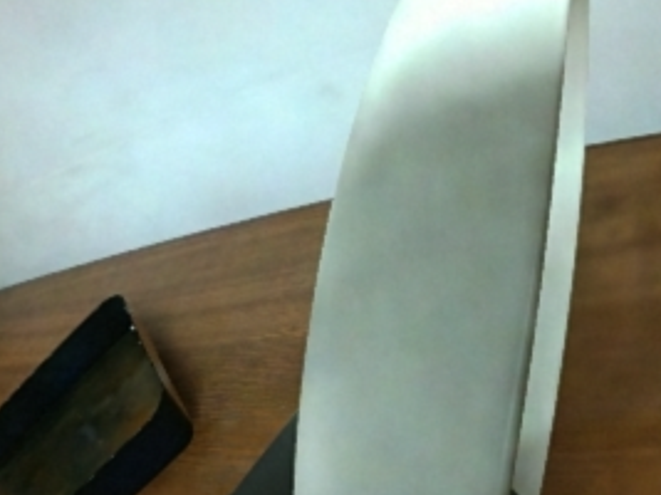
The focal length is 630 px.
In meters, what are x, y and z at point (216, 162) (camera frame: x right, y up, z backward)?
(-0.100, 0.075, -0.546)

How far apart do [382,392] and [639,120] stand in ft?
1.358

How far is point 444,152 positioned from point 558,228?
168mm

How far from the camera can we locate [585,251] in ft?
1.168

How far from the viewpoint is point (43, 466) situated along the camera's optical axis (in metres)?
0.480

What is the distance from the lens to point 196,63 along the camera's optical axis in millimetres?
470

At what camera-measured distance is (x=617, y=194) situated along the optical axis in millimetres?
374

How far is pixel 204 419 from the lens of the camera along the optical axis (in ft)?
1.399

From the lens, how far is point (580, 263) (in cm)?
35.2

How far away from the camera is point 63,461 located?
46.7cm

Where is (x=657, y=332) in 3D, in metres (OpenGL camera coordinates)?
(0.167, -0.042, -0.292)

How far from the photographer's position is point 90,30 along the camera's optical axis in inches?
18.52

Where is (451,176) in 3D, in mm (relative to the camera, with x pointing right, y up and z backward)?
(9, 5, -48)

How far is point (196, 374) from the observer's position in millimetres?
466
